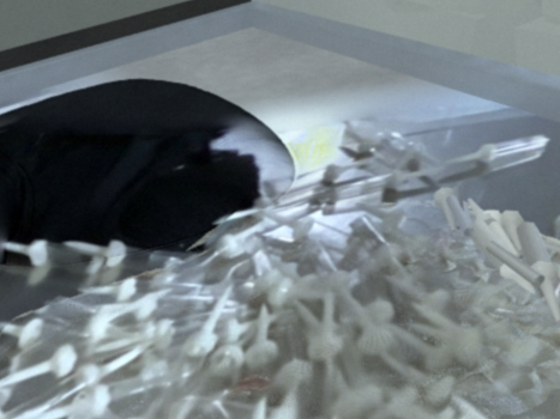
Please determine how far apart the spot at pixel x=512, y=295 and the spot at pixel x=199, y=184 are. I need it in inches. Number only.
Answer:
9.3
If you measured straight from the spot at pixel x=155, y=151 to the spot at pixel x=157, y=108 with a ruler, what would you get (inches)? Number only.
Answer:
4.7
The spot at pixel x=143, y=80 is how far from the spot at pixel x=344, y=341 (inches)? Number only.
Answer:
19.4
